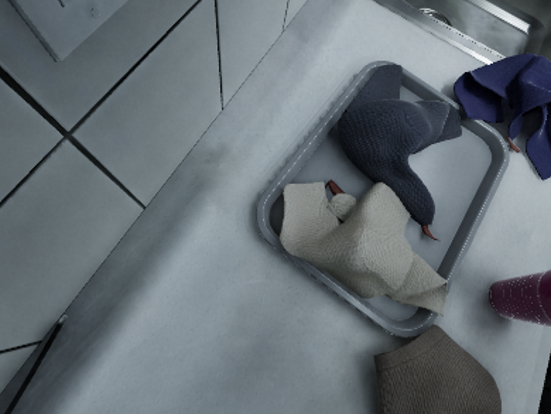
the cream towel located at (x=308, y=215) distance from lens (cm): 42.4
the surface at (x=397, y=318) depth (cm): 41.4
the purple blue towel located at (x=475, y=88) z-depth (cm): 56.0
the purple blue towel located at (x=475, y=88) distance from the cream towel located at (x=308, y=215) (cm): 43.5
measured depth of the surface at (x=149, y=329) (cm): 36.6
